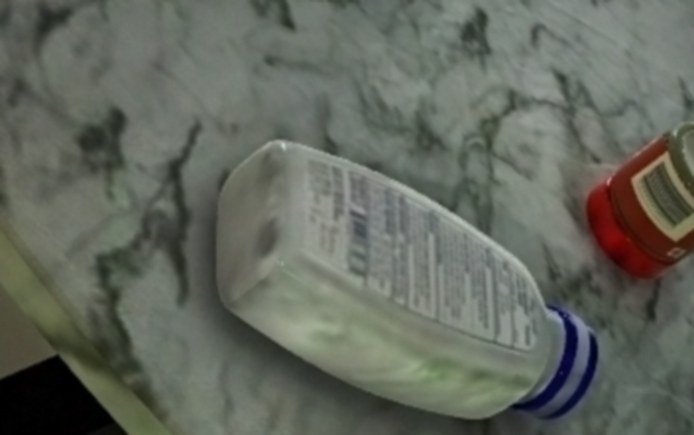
Q1. How far away from the viewer does the container near (x=667, y=219) sit? Reply in plain English.
A1. Approximately 32.1 in.

Q2. How far away from the viewer does the bottle near (x=345, y=296) sit? Reply in plain English.
A2. Approximately 26.1 in.

Q3. How far away from the viewer does the spot at pixel (x=207, y=22) sit? Reply in plain English.
A3. Approximately 29.7 in.

Q4. How far away from the viewer does the spot at pixel (x=291, y=372) sit? Reply in plain English.
A4. Approximately 27.0 in.

Q5. How far away from the viewer does the spot at pixel (x=40, y=231) sit? Reply in plain English.
A5. Approximately 25.5 in.

Q6. How far away from the viewer does the spot at pixel (x=152, y=152) sit? Reply in plain English.
A6. Approximately 27.5 in.

Q7. what is distance between the container near (x=667, y=219) and the bottle near (x=345, y=296)
Reply in plain English.
A7. It's about 7.8 in.

Q8. Given the spot at pixel (x=683, y=402) and the spot at pixel (x=179, y=353), return the one closer to the camera. Reply in plain English.
A8. The spot at pixel (x=179, y=353) is in front.

